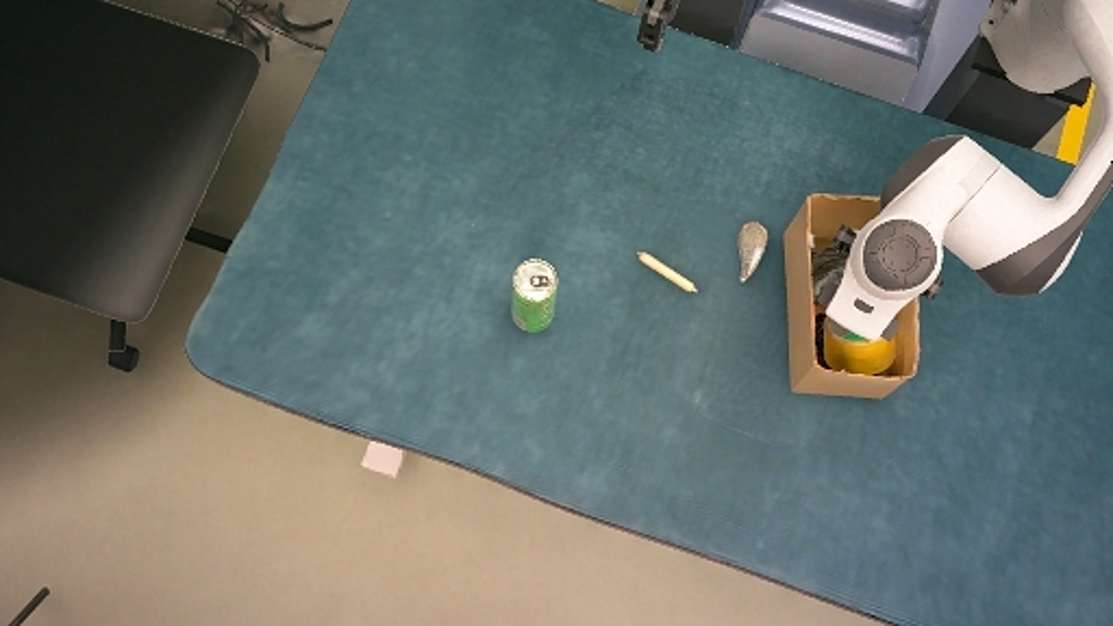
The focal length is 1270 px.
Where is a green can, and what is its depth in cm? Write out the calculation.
Position in the image: (535, 288)
Opposite edges: (513, 294), (556, 297)
Size in pixels = sqrt((556 - 513)^2 + (297 - 294)^2) = 43 px
Actual size: about 5.4 cm
Distance = focal length * actual size / size in pixels = 1270 * 5.4 / 43 = 159.5 cm
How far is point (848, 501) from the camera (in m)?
1.666
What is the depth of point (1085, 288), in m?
1.765
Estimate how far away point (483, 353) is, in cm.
170.6
